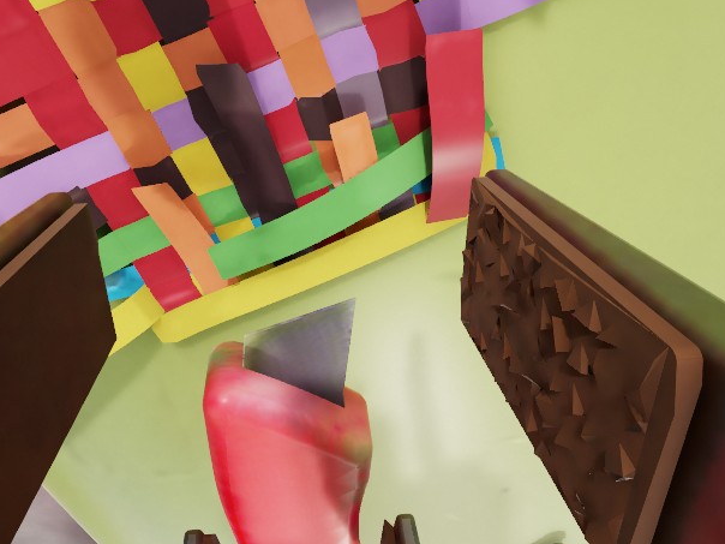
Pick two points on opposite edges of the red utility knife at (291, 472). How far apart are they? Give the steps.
Real span ≈ 2.9 cm
Edge pixels: (214, 481), (370, 463)
Span in pixels = √((370 − 214)² + (481 − 463)²) = 157 px
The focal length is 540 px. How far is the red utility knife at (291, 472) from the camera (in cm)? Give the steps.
Depth = focal length × real span / span in pixels = 540 × 2.9 / 157 = 10.0 cm
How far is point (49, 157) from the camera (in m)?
0.16
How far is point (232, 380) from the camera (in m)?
0.09
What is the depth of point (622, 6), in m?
0.15
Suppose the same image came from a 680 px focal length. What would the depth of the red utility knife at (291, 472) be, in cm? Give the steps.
Depth = focal length × real span / span in pixels = 680 × 2.9 / 157 = 12.6 cm
